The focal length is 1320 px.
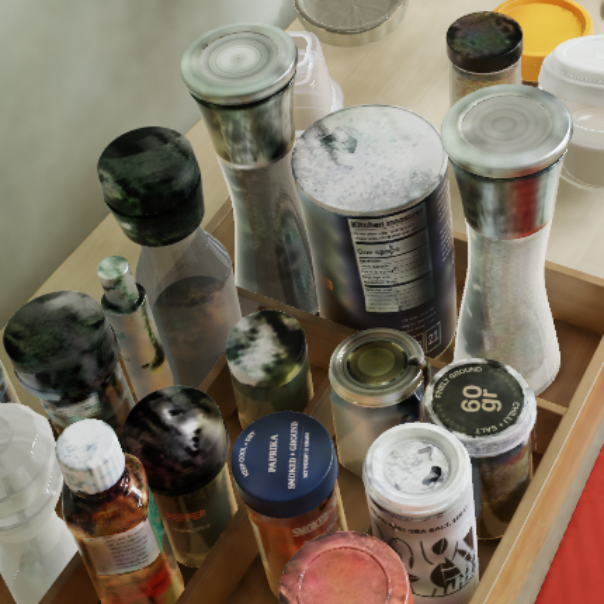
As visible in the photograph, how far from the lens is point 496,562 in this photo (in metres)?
0.66

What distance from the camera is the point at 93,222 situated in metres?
0.92

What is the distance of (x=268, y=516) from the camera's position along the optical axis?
0.63 m

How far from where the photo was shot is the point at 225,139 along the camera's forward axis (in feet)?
2.36

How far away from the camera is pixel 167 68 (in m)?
0.93

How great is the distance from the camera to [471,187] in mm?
649

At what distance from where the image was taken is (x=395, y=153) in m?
0.71

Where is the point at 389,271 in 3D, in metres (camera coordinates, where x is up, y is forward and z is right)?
(0.017, 0.724, 0.048)

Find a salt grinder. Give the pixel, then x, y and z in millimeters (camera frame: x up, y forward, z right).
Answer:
(495, 143), at (77, 638, 94)

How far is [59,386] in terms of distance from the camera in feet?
2.18
